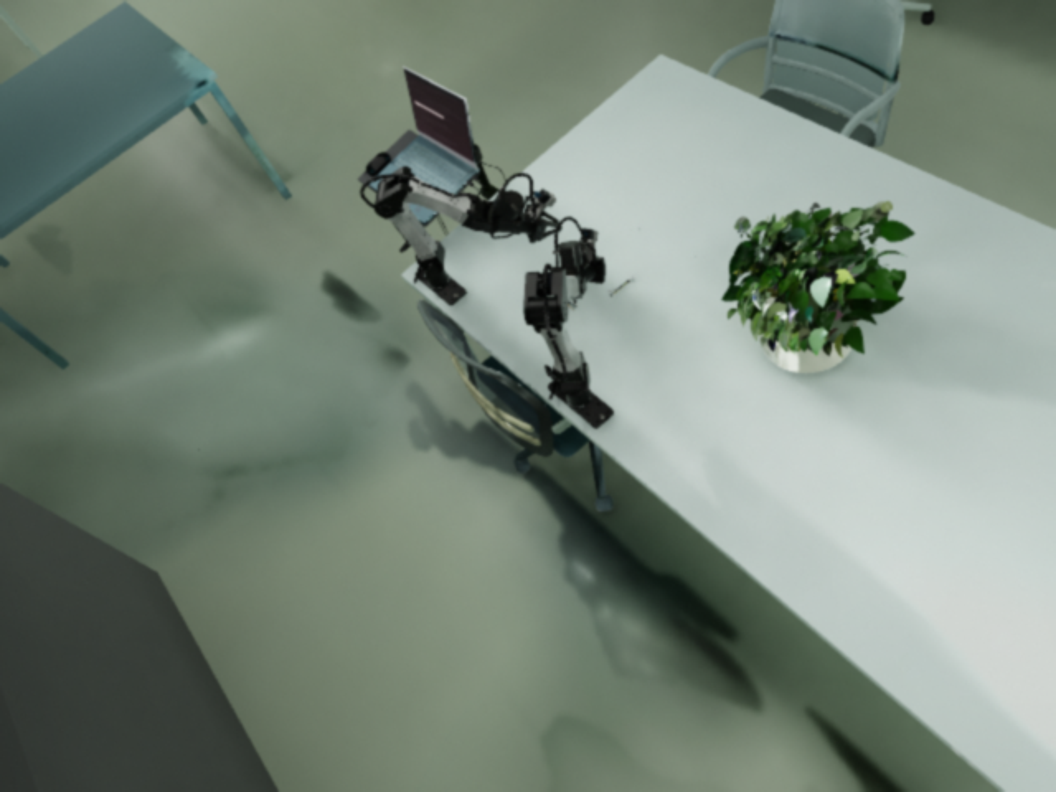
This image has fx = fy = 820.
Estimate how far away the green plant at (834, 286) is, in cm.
182.3
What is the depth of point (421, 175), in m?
2.615
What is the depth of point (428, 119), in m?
2.599
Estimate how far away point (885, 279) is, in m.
1.791
